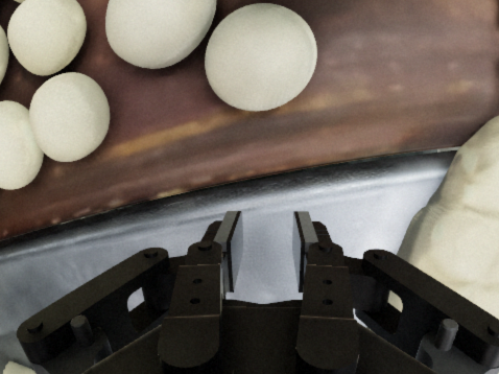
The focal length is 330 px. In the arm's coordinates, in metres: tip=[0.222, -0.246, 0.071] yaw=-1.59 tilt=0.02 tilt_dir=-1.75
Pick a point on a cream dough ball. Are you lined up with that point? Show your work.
Cream dough ball: at (276, 64)
Going straight down, the gripper lands at: (267, 191)
Error right in the image: about 0.003 m
Error up in the image: about 0.079 m
Image right, in the arm's axes = (cos(yaw), sin(yaw)) = (cos(-1.59), sin(-1.59)) = (-0.019, -1.000)
Image up, in the arm's axes = (-sin(yaw), cos(yaw)) = (1.000, -0.019)
Move = error right * image right + error up * image up = 0.003 * (-0.019, -1.000) + 0.079 * (1.000, -0.019) = (0.079, -0.005) m
Target = tip + move = (0.222, -0.246) + (0.079, -0.005) = (0.301, -0.251) m
Length of the move = sqrt(0.079^2 + (-0.005)^2) = 0.079 m
Lined up (within 0.02 m)? 0.079 >= 0.02, so no
